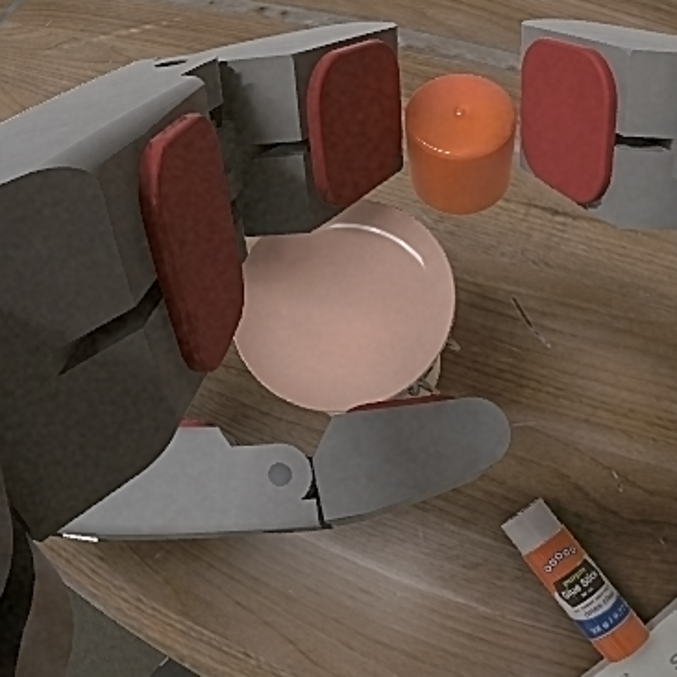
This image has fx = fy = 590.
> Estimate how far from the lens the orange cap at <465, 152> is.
That's 121mm.
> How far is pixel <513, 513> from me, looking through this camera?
It's roughly 303mm from the lens.
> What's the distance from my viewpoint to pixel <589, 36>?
The depth is 91mm.
